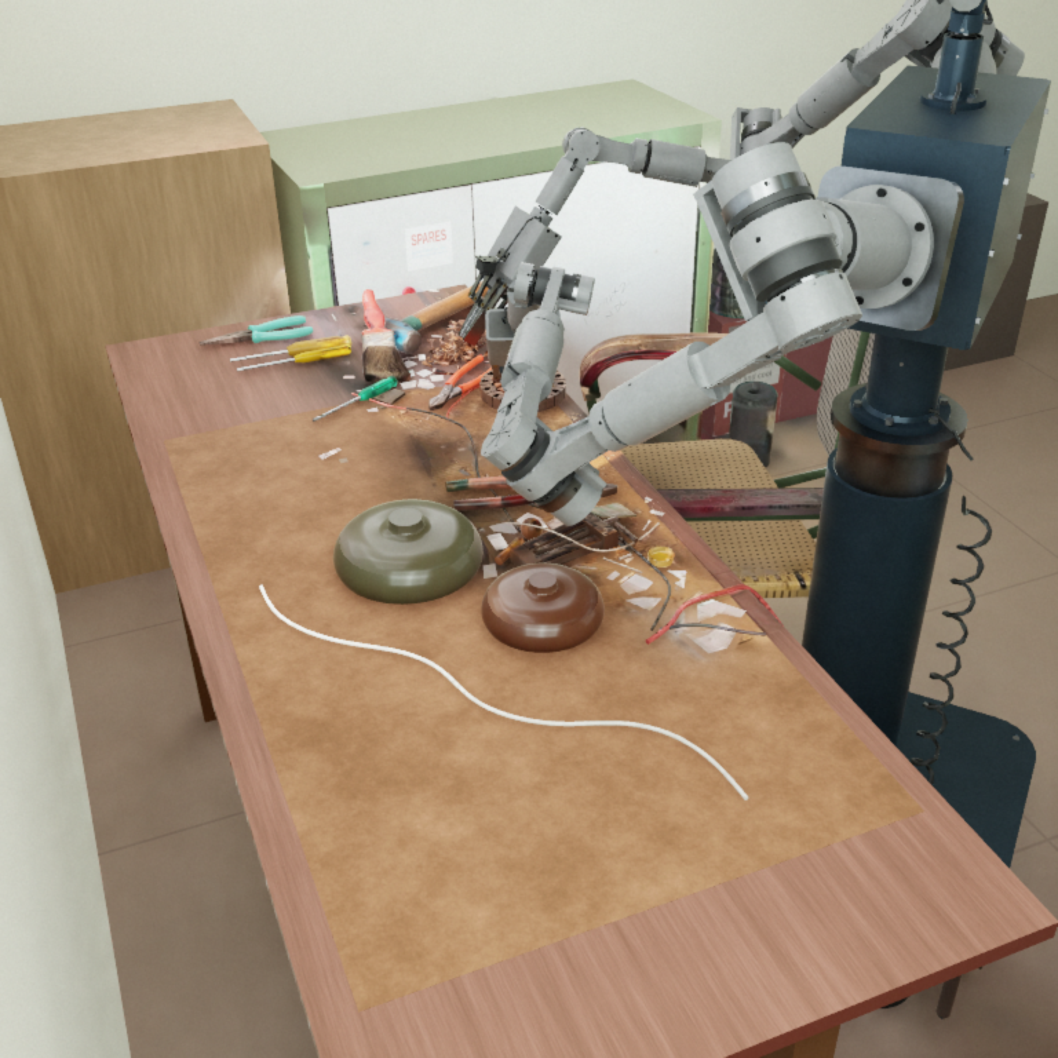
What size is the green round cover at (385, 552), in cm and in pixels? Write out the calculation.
Physical size ≈ 17.7 cm
Edge pixels: (333, 552), (483, 552)
Size in the image = 483 - 333 = 150 px
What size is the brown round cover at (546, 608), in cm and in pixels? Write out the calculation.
Physical size ≈ 13.8 cm
Edge pixels: (481, 608), (604, 608)
Size in the image = 604 - 481 = 123 px
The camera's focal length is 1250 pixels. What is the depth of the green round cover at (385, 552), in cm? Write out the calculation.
Distance from the camera = focal length × physical size / size in the image = 1250 × 17.7 / 150 = 147.5 cm
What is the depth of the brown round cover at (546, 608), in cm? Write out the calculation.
Distance from the camera = focal length × physical size / size in the image = 1250 × 13.8 / 123 = 140.2 cm
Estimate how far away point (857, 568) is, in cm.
158.6
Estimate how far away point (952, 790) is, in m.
1.88
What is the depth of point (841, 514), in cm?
156.8
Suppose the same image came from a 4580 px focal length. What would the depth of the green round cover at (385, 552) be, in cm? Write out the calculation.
Distance from the camera = focal length × physical size / size in the image = 4580 × 17.7 / 150 = 540.4 cm
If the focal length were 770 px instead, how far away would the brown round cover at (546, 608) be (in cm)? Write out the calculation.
Distance from the camera = focal length × physical size / size in the image = 770 × 13.8 / 123 = 86.4 cm
